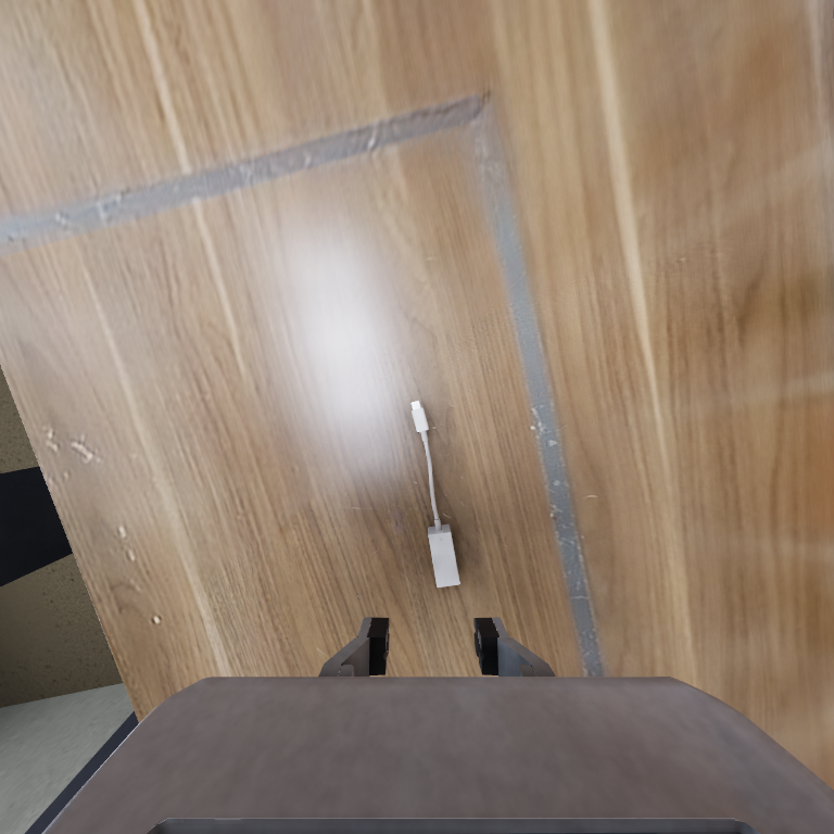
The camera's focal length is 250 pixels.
Input: From the wrist cam's point of view, where is the white connector at 446,546 relative to the gripper's aim, horizontally and vertically? Answer in a sentence.
Output: In the plane normal to the approach direction, the tool must move to align with the white connector at 446,546 by 1.8 centimetres right and 1.6 centimetres up.
Input: In this picture, how far from the camera is the white connector at 446,546? Answer in a sentence.
Output: From the lens, the white connector at 446,546 is about 21.8 centimetres away.
Input: Is the point at 152,272 left or right of the robot hand? Answer in a sentence.
Output: From the hand's current position, the point at 152,272 is to the left.
Input: From the wrist camera, does the point at 349,474 show up left or right of the gripper? Answer in a sentence.
Output: To grasp the point at 349,474, the jaws have to slide left.
Input: The point at 829,420: still ahead of the fingertips after they advance 4 centimetres in the direction they face?
Output: Yes
Input: From the wrist cam's point of view, where is the point at 829,420 relative to the gripper's aim, horizontally and vertically? Answer in a sentence.
Output: Lining up the fingers on the point at 829,420 means moving them 35.6 centimetres right and 12.5 centimetres up.
